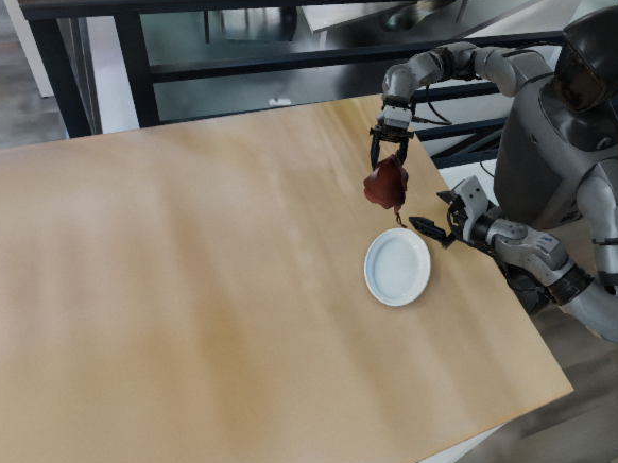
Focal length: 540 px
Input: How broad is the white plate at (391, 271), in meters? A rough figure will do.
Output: 0.13 metres.
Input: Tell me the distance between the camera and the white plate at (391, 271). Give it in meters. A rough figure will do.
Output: 1.03 metres.
